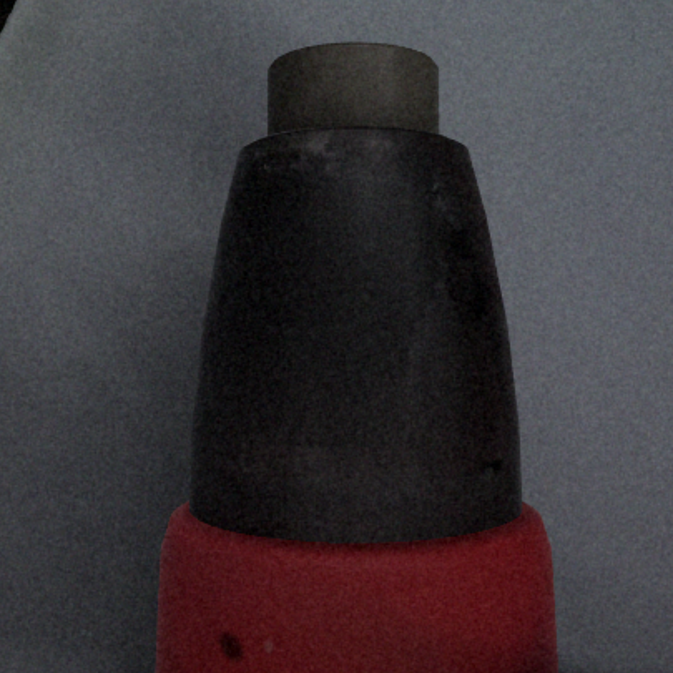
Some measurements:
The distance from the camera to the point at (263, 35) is 229 mm.
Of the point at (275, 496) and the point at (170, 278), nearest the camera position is the point at (275, 496).
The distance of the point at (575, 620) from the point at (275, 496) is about 157 mm.
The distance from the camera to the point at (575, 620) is 259 mm.
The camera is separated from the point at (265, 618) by 132 mm.
